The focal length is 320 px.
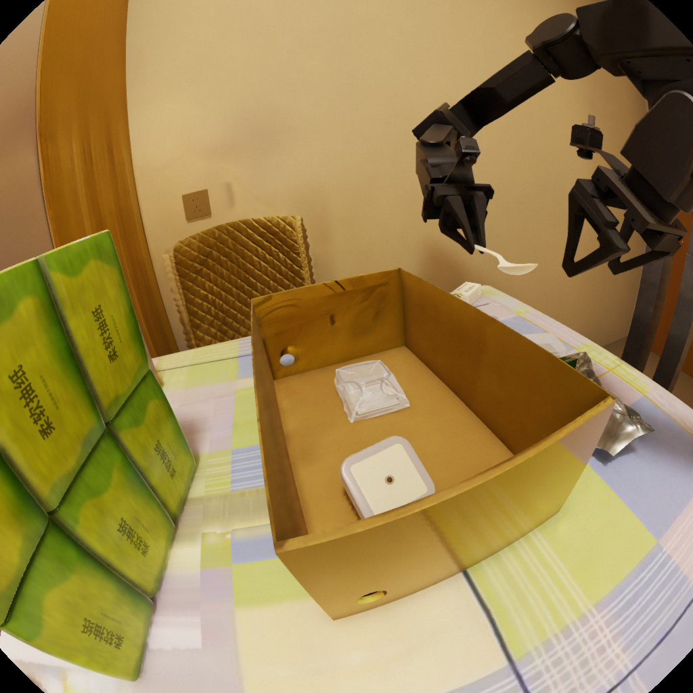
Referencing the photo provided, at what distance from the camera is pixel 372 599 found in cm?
16.4

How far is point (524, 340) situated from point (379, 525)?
0.19 metres

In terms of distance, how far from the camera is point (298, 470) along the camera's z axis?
297 mm

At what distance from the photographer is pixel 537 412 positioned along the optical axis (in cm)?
22.7

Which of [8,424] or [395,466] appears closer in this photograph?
[8,424]

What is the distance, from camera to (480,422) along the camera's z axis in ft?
1.04

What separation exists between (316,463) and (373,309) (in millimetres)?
230

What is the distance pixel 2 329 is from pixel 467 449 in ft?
1.22

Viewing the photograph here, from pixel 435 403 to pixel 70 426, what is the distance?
352 millimetres

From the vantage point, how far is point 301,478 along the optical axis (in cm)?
28.7

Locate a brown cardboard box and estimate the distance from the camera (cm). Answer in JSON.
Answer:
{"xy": [510, 478], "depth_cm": 13.2}

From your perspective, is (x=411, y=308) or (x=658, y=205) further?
(x=411, y=308)

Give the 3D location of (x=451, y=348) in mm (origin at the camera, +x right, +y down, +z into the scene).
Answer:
(121, 2, 352)

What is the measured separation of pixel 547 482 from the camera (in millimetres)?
157

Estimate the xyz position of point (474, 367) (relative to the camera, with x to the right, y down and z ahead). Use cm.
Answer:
(13.4, 2.2, 31.2)

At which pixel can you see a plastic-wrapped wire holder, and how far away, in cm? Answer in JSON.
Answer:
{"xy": [383, 391], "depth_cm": 35.8}

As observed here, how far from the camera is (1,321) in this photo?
90mm

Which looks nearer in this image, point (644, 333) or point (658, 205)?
point (658, 205)

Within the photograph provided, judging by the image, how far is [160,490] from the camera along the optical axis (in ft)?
0.74

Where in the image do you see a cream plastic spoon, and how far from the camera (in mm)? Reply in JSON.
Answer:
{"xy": [517, 267], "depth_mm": 260}
